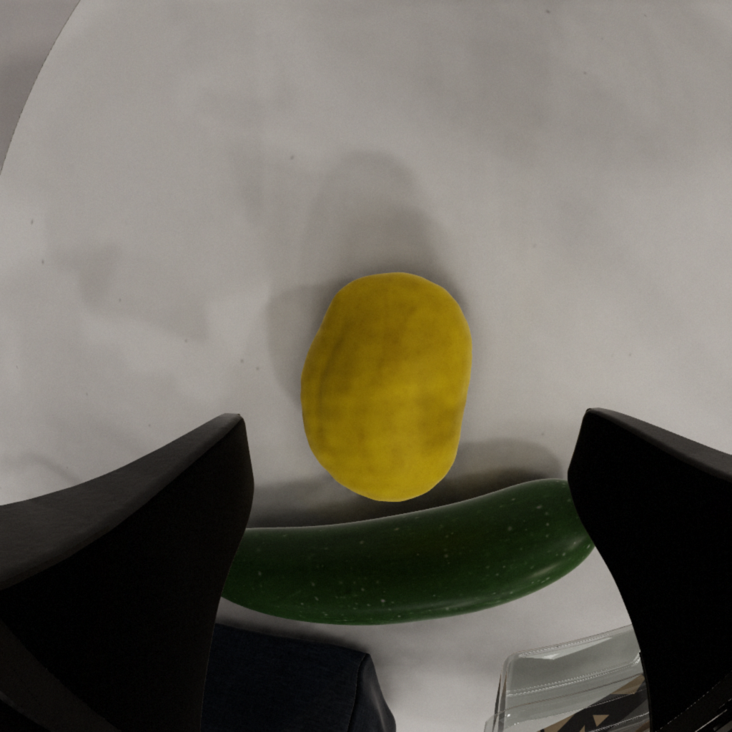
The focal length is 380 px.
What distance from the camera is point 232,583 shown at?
12.5 cm

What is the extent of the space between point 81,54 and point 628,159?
251mm

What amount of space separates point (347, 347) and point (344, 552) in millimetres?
78

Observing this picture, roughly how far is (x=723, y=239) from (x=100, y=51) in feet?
0.946

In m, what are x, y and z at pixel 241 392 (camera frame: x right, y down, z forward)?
(-0.048, 0.010, 0.139)

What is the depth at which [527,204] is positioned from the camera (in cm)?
10.7

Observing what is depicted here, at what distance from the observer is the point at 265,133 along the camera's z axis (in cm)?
11.1

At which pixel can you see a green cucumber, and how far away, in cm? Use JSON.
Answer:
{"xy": [500, 528], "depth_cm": 10.7}

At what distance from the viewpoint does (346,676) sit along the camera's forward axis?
0.154 metres

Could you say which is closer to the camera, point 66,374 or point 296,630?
point 66,374

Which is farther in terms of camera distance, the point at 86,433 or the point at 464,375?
the point at 86,433

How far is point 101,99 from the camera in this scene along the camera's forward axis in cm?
11.0

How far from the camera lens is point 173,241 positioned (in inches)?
4.95

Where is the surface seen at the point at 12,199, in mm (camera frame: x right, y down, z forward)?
(-198, -93, 129)

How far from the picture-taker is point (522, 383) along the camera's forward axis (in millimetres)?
124

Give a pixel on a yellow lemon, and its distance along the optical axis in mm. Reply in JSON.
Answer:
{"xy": [389, 372], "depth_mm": 82}

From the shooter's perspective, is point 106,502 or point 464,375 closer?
point 106,502

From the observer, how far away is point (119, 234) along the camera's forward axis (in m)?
0.128

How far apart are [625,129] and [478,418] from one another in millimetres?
121
